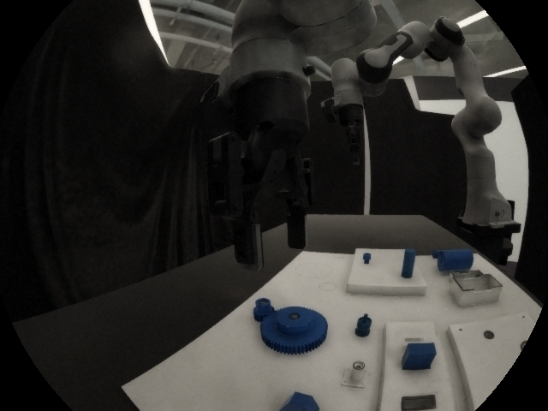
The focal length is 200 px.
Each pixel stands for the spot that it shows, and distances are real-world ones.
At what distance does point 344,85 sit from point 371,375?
0.633m

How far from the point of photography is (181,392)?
0.271ft

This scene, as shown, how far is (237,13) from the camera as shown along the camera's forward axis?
15.9 centimetres

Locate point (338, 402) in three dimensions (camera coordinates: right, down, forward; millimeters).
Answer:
(41, 126, 76)

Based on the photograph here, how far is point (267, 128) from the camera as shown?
0.161 metres

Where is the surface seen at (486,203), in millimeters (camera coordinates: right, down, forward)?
(620, -6, 336)

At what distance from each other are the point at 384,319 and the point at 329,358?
77 millimetres

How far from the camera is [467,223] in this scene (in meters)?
0.416

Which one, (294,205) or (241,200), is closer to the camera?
(241,200)

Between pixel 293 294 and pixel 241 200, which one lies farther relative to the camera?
pixel 293 294

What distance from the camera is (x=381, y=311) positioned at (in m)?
0.171

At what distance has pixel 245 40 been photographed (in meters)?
0.148

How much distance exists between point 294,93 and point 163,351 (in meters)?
0.265

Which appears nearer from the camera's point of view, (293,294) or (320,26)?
(320,26)

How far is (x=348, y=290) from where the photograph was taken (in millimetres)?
221

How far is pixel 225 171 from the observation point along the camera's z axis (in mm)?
128

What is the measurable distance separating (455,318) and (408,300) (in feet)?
0.212
